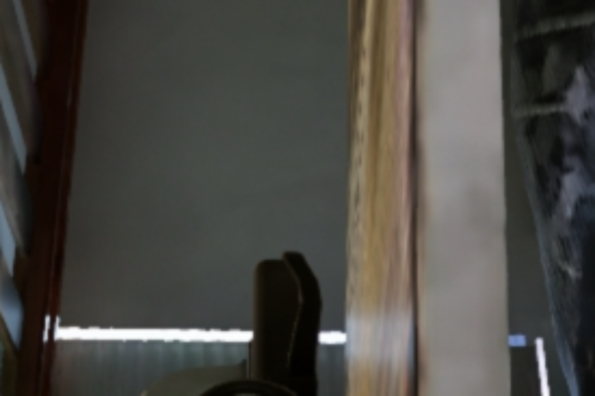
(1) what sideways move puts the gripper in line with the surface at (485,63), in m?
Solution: 0.005 right
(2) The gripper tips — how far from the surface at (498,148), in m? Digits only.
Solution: 0.029
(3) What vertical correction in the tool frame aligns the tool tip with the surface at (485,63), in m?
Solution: 0.027 up
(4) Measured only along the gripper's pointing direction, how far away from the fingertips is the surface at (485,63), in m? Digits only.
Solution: 0.031
